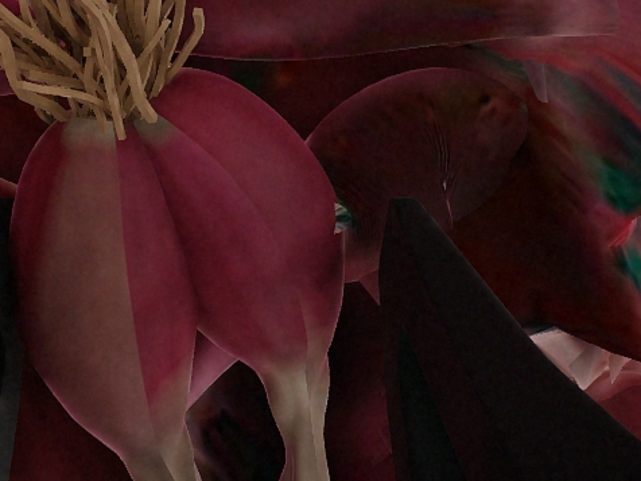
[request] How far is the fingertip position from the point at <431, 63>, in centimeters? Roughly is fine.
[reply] About 4 cm
